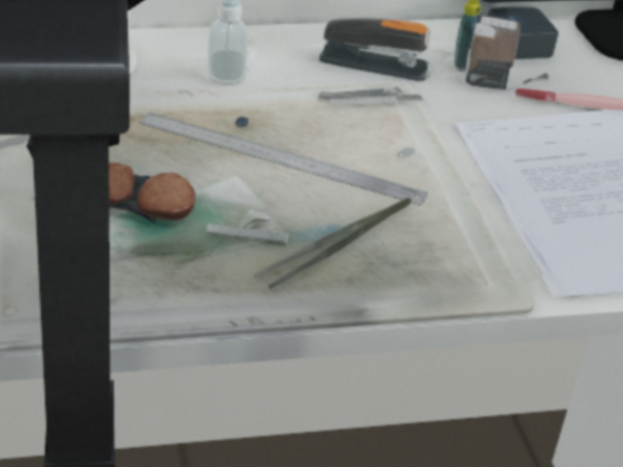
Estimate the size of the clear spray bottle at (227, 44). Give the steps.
True size ≈ 7.4 cm
Edge pixels: (227, 21), (227, 82)
Size in pixels = 82 − 21 = 61 px
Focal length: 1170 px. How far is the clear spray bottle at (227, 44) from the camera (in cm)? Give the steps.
Distance = focal length × true size ÷ size in pixels = 1170 × 7.4 ÷ 61 = 141.9 cm
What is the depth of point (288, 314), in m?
1.037
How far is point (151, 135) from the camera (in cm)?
126.4
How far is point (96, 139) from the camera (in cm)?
62.0
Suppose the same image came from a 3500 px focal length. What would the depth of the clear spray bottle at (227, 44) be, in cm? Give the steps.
Distance = focal length × true size ÷ size in pixels = 3500 × 7.4 ÷ 61 = 424.6 cm
